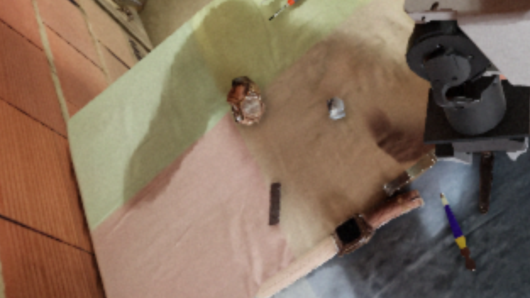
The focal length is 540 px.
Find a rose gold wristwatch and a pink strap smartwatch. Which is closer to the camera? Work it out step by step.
Rose gold wristwatch: at (248, 99), depth: about 82.8 cm
Pink strap smartwatch: at (354, 237), depth: about 66.6 cm
Compare the depths: 66.6 < 82.8
Closer: pink strap smartwatch
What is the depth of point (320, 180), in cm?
73.8
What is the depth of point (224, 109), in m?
0.872
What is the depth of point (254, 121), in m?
0.819
